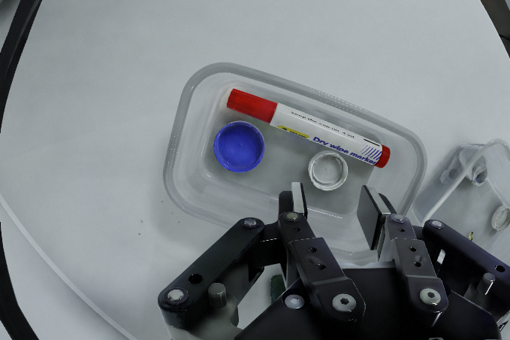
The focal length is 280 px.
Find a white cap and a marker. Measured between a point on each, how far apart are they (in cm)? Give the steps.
White cap: at (335, 169), depth: about 23.6 cm
Marker: at (359, 144), depth: about 21.4 cm
Offset in the image plane: about 2.5 cm
Depth offset = 23.6 - 21.4 = 2.2 cm
Straight-line distance = sqrt(offset in the image plane^2 + depth offset^2) = sqrt(2.5^2 + 2.2^2) = 3.3 cm
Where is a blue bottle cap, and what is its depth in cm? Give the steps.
Pixel: (242, 137)
Opposite edges: (213, 146), (264, 146)
Span in pixels = 264 - 213 = 51 px
Real span: about 4.0 cm
Distance from the camera = focal length * real span / span in pixels = 280 * 4.0 / 51 = 22.0 cm
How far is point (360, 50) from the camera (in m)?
0.212
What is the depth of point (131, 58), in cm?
20.4
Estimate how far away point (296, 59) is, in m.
0.212
